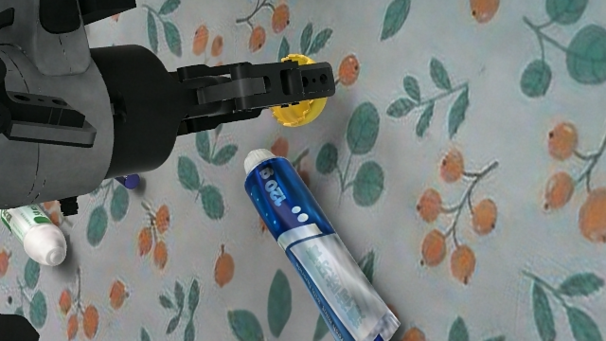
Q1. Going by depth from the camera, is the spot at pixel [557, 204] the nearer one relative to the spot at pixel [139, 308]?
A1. yes

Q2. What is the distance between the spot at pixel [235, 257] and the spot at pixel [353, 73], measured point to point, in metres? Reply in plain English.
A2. About 0.173 m, straight-line.

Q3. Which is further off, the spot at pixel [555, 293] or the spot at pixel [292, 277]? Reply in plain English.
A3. It's the spot at pixel [292, 277].

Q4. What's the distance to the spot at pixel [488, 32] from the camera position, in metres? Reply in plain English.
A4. 0.739 m or so.

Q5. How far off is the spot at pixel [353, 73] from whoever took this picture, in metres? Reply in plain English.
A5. I'd say 0.832 m.

